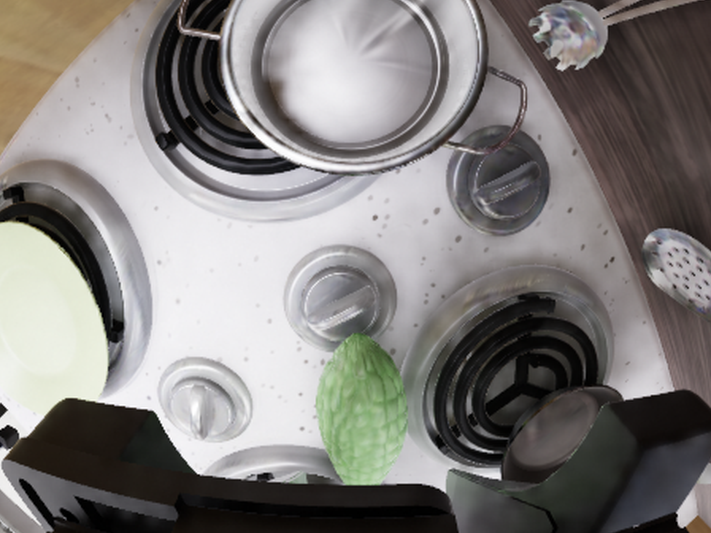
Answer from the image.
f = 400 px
The nearer to the camera, of the small silver hanging utensil near (x=565, y=30) and the small silver pot near (x=354, y=65), is the small silver hanging utensil.
The small silver pot near (x=354, y=65) lies at a distance from the green toy vegetable near (x=356, y=427) of about 5.6 in.
The depth of the green toy vegetable near (x=356, y=427) is 6.1 in.
The camera sees the light green plate near (x=45, y=319) at a depth of 6.1 in.
The distance from the camera to the surface at (x=526, y=7) is 5.2 in.
The small silver hanging utensil near (x=565, y=30) and the light green plate near (x=45, y=319) are 9.8 in apart.
From the viewpoint of this photo, the surface at (x=445, y=76) is 5.5 in away.
